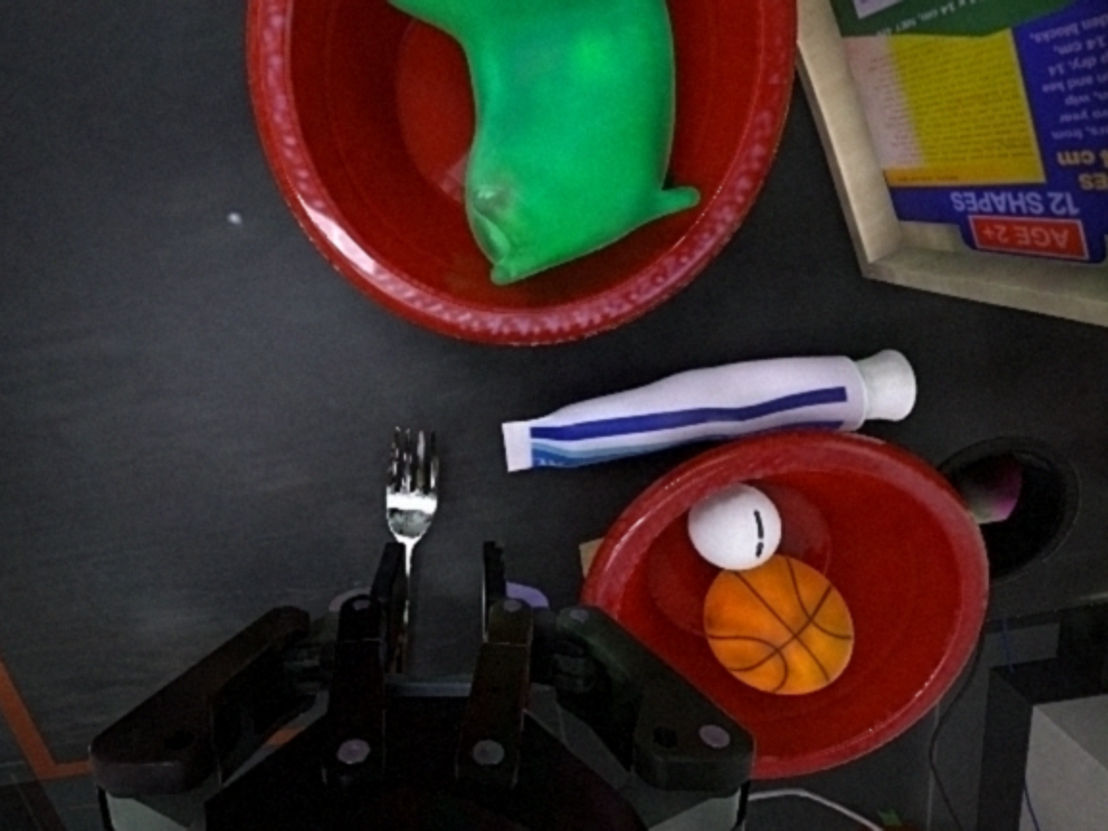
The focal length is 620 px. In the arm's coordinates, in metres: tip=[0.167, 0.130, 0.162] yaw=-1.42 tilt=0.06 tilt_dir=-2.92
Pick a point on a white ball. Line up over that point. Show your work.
White ball: pixel (737, 514)
Where the gripper would land: (452, 469)
Gap right in the picture ~ 0.126 m
Gap up in the picture ~ -0.006 m
Picture right, in the arm's axes = (cos(yaw), sin(yaw)) = (cos(-1.42), sin(-1.42)) = (0.150, -0.989)
Picture up, in the arm's axes = (-sin(yaw), cos(yaw)) = (0.989, 0.150)
Move = gap right * picture right + gap up * picture up = 0.126 * (0.150, -0.989) + (-0.006) * (0.989, 0.150) = (0.013, -0.126) m
Goal = tip + move = (0.167, 0.130) + (0.013, -0.126) = (0.180, 0.004) m
Length of the move = sqrt(0.013**2 + (-0.126)**2) = 0.127 m
Lined up already (within 0.02 m)? 0.127 >= 0.02, so no
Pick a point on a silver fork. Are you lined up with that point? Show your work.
Silver fork: pixel (408, 522)
Where the gripper would land: (452, 469)
Gap right in the picture ~ -0.022 m
Gap up in the picture ~ -0.026 m
Picture right, in the arm's axes = (cos(yaw), sin(yaw)) = (cos(-1.42), sin(-1.42)) = (0.150, -0.989)
Picture up, in the arm's axes = (-sin(yaw), cos(yaw)) = (0.989, 0.150)
Move = gap right * picture right + gap up * picture up = -0.022 * (0.150, -0.989) + (-0.026) * (0.989, 0.150) = (-0.029, 0.018) m
Goal = tip + move = (0.167, 0.130) + (-0.029, 0.018) = (0.138, 0.148) m
Length of the move = sqrt((-0.029)**2 + 0.018**2) = 0.034 m
Lined up (within 0.02 m)? 0.034 >= 0.02, so no
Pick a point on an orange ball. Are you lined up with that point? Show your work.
Orange ball: pixel (785, 649)
Where the gripper would land: (452, 469)
Gap right in the picture ~ 0.142 m
Gap up in the picture ~ -0.056 m
Picture right, in the arm's axes = (cos(yaw), sin(yaw)) = (cos(-1.42), sin(-1.42)) = (0.150, -0.989)
Picture up, in the arm's axes = (-sin(yaw), cos(yaw)) = (0.989, 0.150)
Move = gap right * picture right + gap up * picture up = 0.142 * (0.150, -0.989) + (-0.056) * (0.989, 0.150) = (-0.034, -0.149) m
Goal = tip + move = (0.167, 0.130) + (-0.034, -0.149) = (0.133, -0.019) m
Length of the move = sqrt((-0.034)**2 + (-0.149)**2) = 0.153 m
Lined up (within 0.02 m)? 0.153 >= 0.02, so no
